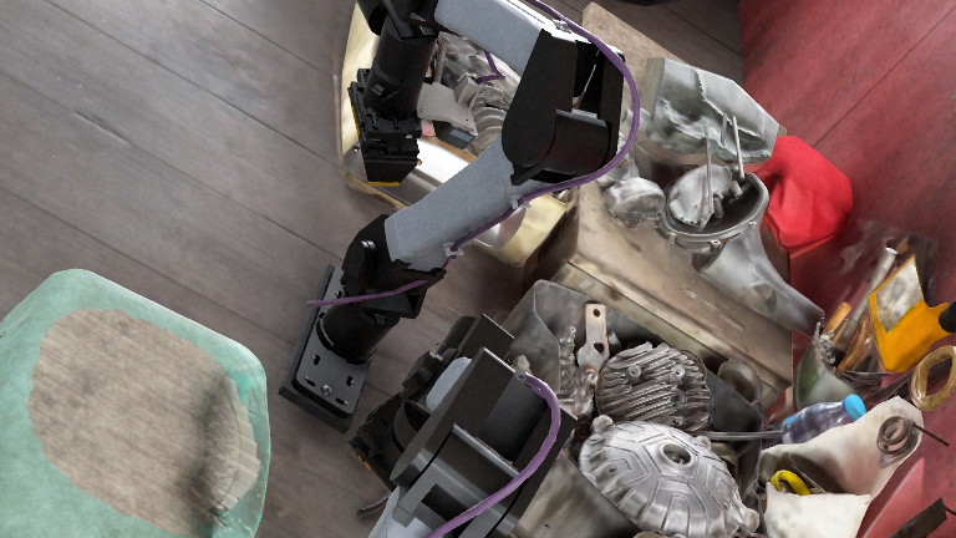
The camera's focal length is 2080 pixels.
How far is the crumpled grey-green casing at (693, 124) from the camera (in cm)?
254.2
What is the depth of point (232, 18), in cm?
249.3
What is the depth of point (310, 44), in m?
2.556
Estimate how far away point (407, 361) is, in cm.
227.1
